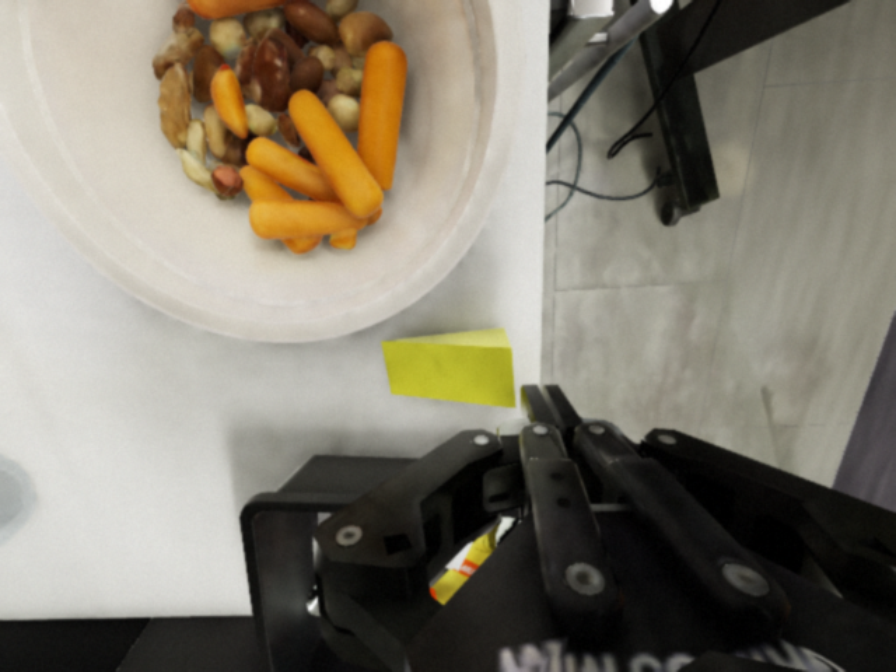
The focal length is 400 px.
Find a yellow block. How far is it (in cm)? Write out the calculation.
Pixel: (465, 378)
Edge pixels: (445, 334), (452, 400)
Span in the image = sqrt((452 - 445)^2 + (400 - 334)^2) = 66 px
Real span: about 3.2 cm
Depth = focal length * real span / span in the image = 400 * 3.2 / 66 = 19.4 cm
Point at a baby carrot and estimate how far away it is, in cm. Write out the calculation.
Pixel: (296, 223)
Edge pixels: (308, 200), (308, 236)
Span in the image = 236 - 200 = 36 px
Real span: about 1.3 cm
Depth = focal length * real span / span in the image = 400 * 1.3 / 36 = 14.4 cm
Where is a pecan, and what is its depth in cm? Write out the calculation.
Pixel: (269, 66)
Edge pixels: (236, 77), (289, 74)
Span in the image = sqrt((289 - 236)^2 + (77 - 74)^2) = 53 px
Real span: about 1.9 cm
Depth = focal length * real span / span in the image = 400 * 1.9 / 53 = 14.3 cm
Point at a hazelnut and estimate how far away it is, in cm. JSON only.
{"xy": [347, 121], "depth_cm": 15.3}
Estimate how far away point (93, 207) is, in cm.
12.9
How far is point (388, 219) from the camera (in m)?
0.170
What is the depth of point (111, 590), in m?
0.257
